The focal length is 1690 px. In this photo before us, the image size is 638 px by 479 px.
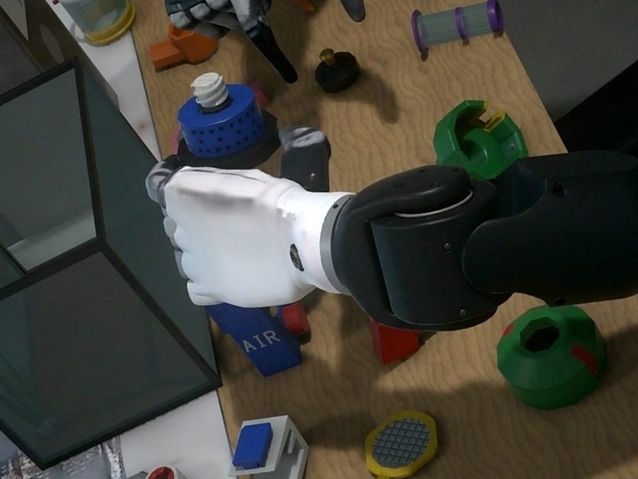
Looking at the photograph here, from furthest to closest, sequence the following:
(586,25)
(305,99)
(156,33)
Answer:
(586,25)
(156,33)
(305,99)

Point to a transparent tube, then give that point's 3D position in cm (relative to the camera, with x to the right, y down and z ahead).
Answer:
[491,14], at (12.5, -16.3, 122.8)

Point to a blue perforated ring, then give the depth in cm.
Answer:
(218, 133), 101.5 cm

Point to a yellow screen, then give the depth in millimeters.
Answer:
(398, 431), 1045 millimeters

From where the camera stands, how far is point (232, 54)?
1370 mm

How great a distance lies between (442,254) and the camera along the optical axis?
0.84m

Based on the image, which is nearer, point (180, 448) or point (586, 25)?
point (180, 448)

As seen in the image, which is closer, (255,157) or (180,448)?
(255,157)

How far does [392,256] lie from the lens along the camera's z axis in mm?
851

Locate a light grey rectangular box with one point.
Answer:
(277, 458)

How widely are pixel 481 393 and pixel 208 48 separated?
0.46m

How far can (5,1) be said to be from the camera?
1222 millimetres

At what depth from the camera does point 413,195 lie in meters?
0.84

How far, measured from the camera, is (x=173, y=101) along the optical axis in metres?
1.37

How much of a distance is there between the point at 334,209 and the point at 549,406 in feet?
0.68

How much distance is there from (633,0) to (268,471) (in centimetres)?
146.7

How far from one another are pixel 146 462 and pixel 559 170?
15.81 inches

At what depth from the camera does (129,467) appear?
3.716 feet

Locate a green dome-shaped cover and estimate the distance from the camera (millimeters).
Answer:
(534,378), 996 millimeters

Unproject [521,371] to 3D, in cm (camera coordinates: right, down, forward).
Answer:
(12.0, 7.8, 100.2)

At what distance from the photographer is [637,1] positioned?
2.33 metres

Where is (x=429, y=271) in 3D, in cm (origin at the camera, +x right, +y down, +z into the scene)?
(5.5, 1.6, 84.2)
